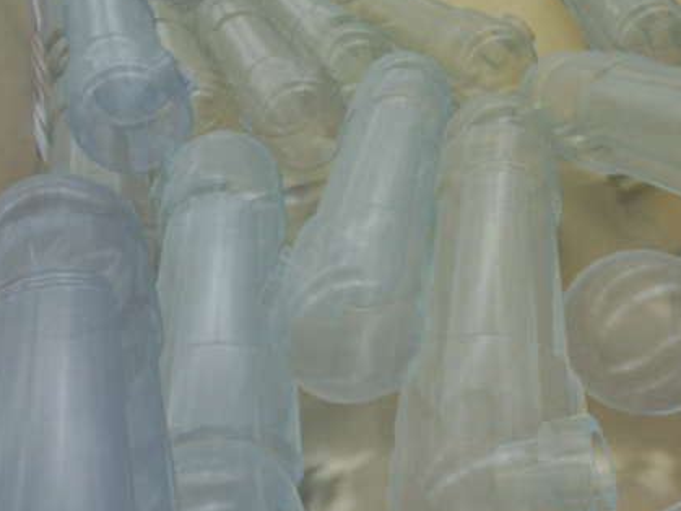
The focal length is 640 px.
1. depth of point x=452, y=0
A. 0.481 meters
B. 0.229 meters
B
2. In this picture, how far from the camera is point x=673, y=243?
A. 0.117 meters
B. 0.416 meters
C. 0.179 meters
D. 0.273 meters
A
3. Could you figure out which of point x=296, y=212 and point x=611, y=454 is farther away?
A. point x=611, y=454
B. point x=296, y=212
B
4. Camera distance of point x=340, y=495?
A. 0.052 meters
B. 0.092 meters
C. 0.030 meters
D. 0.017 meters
B
